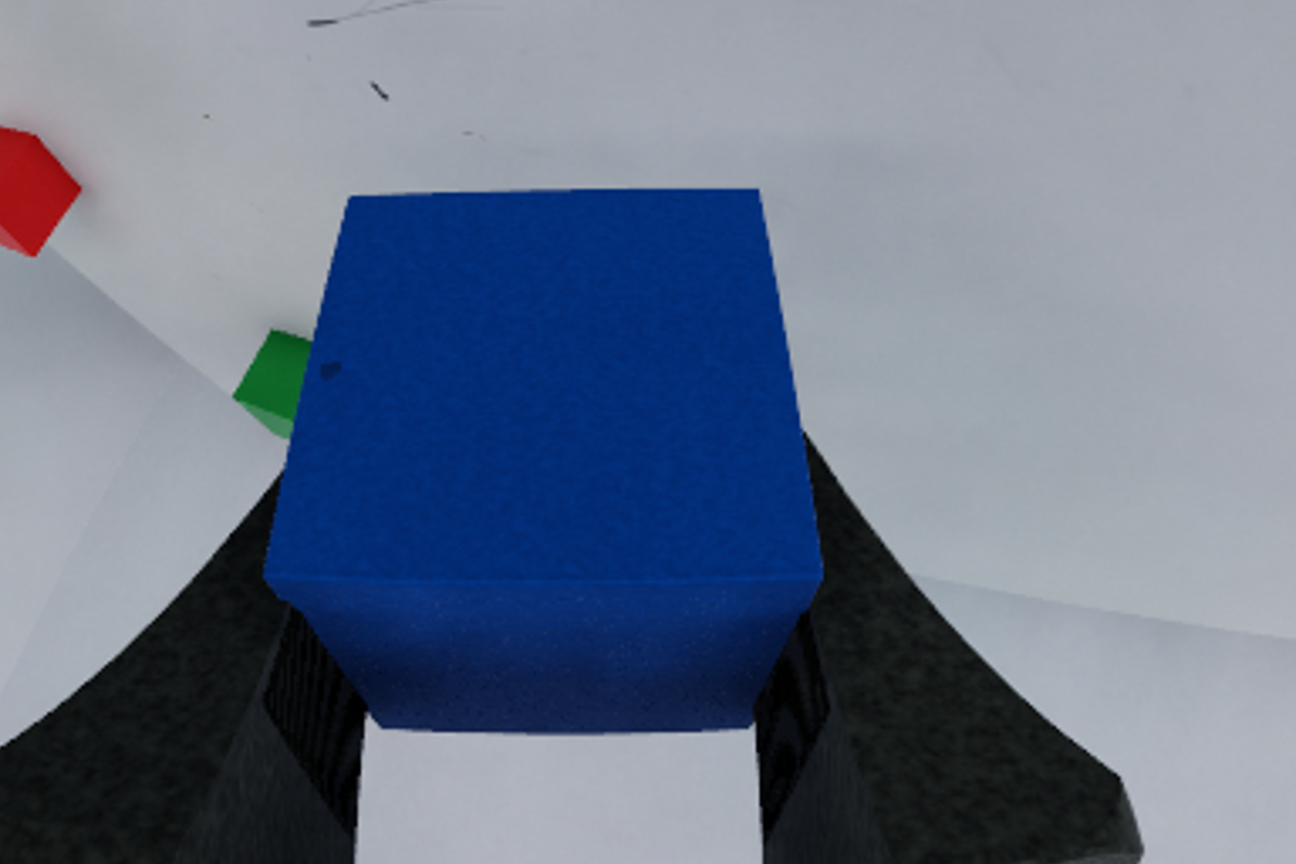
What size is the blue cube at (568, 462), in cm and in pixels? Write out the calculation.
Real span ≈ 4.9 cm
Edge pixels: (283, 462), (806, 462)
Span in pixels = 806 − 283 = 523 px
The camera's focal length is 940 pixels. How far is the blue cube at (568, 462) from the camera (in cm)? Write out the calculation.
Depth = focal length × real span ÷ span in pixels = 940 × 4.9 ÷ 523 = 8.8 cm
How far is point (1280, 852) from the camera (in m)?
0.296
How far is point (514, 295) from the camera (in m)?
0.097
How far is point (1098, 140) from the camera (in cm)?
17.9
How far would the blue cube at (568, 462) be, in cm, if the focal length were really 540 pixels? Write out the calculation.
Depth = focal length × real span ÷ span in pixels = 540 × 4.9 ÷ 523 = 5.1 cm
